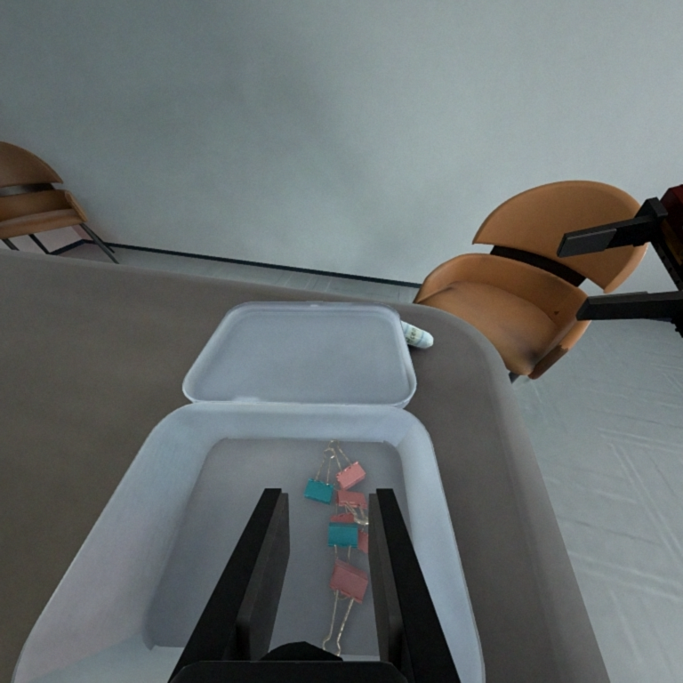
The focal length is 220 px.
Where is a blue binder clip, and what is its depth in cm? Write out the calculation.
Pixel: (341, 538)
Edge pixels: (328, 542), (357, 542)
Size in the image = 357 - 328 = 29 px
Actual size ≈ 2.4 cm
Depth = focal length * actual size / size in the image = 220 * 2.4 / 29 = 18.2 cm
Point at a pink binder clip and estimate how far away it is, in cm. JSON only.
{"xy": [348, 583], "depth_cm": 15.9}
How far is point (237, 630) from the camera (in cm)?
4.8
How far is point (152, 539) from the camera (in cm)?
16.9
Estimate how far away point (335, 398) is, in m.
0.208
